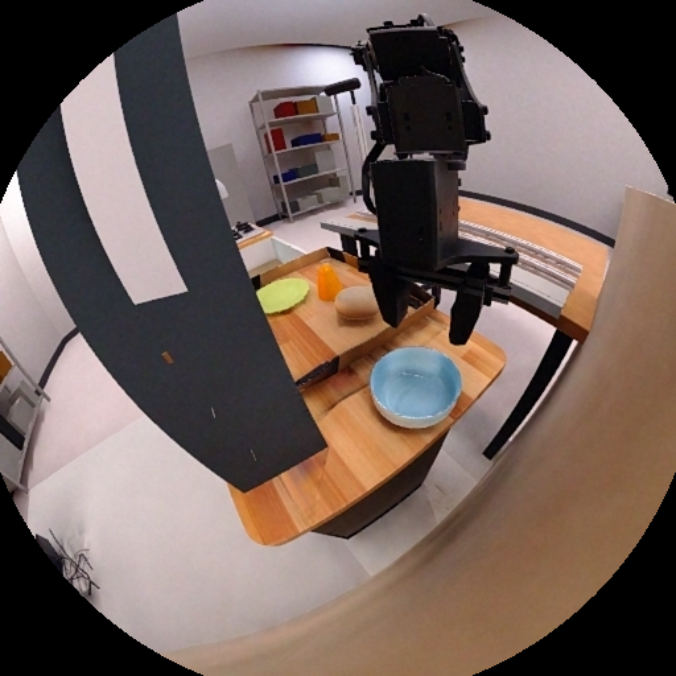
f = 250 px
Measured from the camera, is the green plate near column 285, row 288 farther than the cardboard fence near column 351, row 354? Yes.
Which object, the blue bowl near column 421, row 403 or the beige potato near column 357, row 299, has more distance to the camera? The beige potato.
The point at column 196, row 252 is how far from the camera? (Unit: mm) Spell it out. Eighty-four millimetres.
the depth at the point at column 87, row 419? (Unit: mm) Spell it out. Nine hundred forty-three millimetres.
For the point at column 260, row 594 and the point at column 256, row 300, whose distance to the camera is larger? The point at column 260, row 594.
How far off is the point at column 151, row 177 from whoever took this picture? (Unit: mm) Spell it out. Sixty millimetres.
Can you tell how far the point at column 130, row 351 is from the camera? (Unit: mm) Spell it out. Eighty-two millimetres.
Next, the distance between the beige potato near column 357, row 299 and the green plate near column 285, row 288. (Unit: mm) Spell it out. One hundred sixty-three millimetres.
